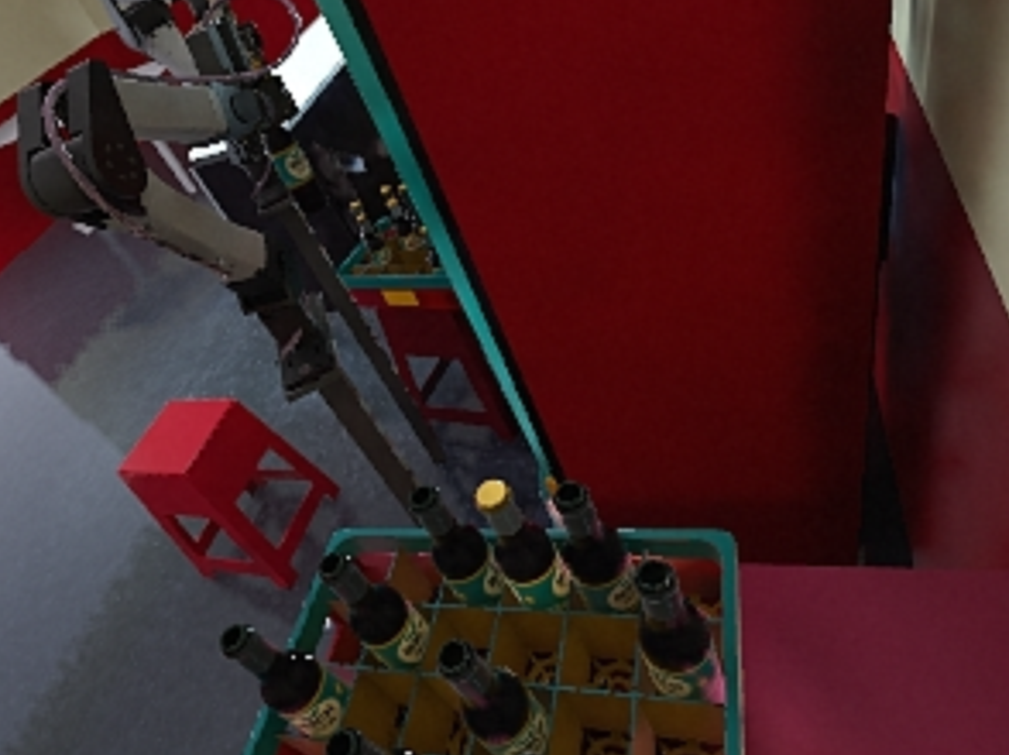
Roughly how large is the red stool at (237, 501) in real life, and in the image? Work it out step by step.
Real size ≈ 50.4 cm
Edge pixels: (150, 429), (294, 549)
Apparent size = √((294 − 150)² + (549 − 429)²) = 187 px
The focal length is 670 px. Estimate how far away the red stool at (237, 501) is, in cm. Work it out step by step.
Depth = focal length × real size / apparent size = 670 × 50.4 / 187 = 180.6 cm
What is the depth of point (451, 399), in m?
2.193
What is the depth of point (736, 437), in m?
1.140
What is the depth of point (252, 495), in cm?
221.5
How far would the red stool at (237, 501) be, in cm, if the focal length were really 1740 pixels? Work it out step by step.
Depth = focal length × real size / apparent size = 1740 × 50.4 / 187 = 469.0 cm
